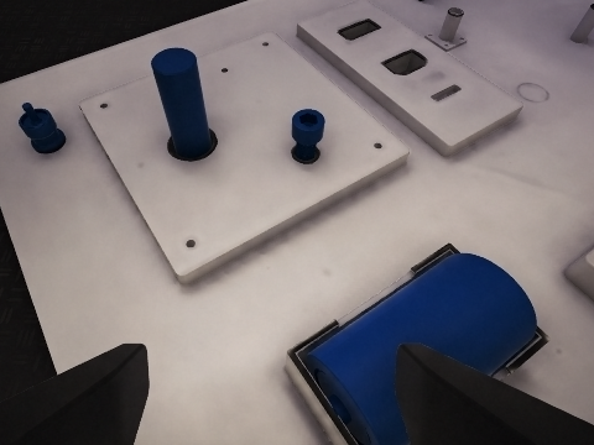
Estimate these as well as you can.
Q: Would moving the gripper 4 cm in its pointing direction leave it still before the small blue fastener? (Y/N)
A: Y
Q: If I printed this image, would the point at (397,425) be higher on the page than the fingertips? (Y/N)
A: N
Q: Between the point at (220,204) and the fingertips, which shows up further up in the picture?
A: the point at (220,204)
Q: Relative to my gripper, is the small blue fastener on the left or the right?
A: right
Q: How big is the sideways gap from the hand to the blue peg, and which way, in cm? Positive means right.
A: -3.5
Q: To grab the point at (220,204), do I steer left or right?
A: left
